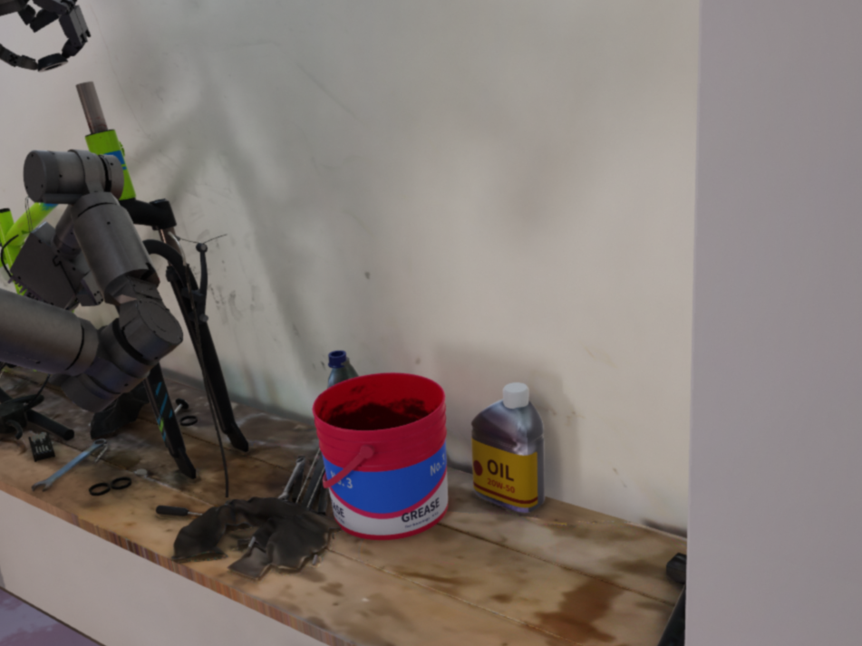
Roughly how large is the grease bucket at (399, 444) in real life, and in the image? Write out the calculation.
Physical size ≈ 27.0 cm
Edge pixels: (376, 373), (389, 539)
Size in pixels = √((389 - 376)² + (539 - 373)²) = 167 px
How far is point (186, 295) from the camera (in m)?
1.807
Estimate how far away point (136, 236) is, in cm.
134.9
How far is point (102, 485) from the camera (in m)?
1.823
